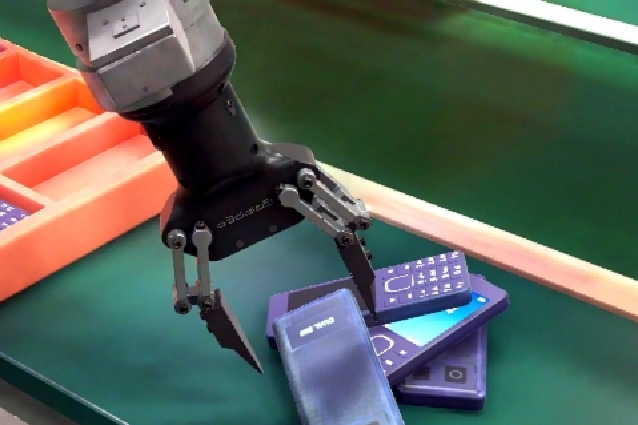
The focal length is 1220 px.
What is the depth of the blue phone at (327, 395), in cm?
72.2
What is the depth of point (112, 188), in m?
0.872
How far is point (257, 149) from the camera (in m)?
0.642
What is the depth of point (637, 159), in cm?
100.9
